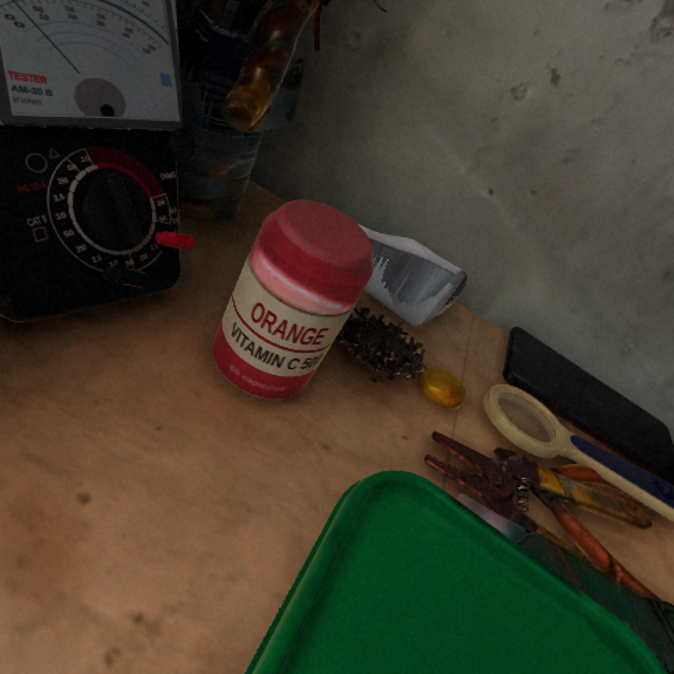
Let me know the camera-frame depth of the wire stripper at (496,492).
approx. 30 centimetres
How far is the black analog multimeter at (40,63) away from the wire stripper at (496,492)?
approx. 32 centimetres
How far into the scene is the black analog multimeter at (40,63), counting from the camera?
approx. 21 centimetres
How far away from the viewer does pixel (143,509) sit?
approx. 21 centimetres
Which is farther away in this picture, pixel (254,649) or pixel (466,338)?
pixel (466,338)
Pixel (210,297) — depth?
approx. 32 centimetres
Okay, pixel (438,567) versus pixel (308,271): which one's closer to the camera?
pixel (438,567)
